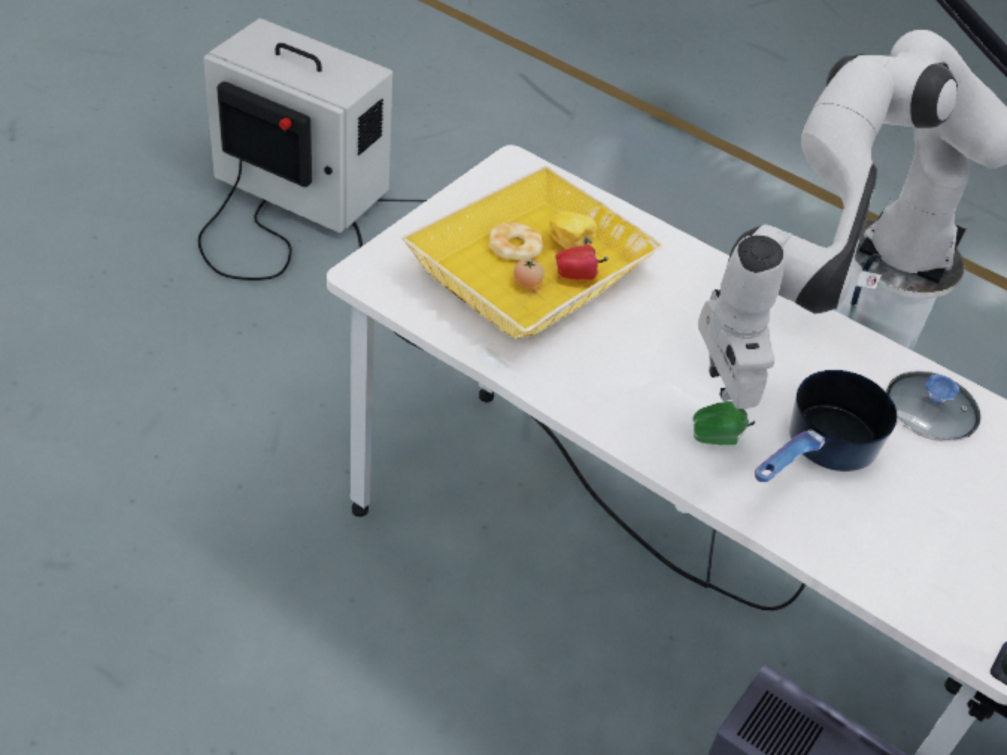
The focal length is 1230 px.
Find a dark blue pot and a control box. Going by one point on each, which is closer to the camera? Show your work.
Dark blue pot: at (825, 415), depth ~ 221.0 cm
Control box: at (322, 129), depth ~ 334.1 cm
Depths: 221.0 < 334.1
Closer: dark blue pot
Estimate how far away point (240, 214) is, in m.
3.633
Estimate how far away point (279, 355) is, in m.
3.241
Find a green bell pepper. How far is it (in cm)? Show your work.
Position in the image: (707, 427)
Edge pixels: (693, 423), (754, 423)
Size in the image = 754 - 693 = 61 px
Real size ~ 11.1 cm
Depth = focal length * real size / size in the image = 1230 * 11.1 / 61 = 223.8 cm
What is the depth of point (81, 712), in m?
2.492
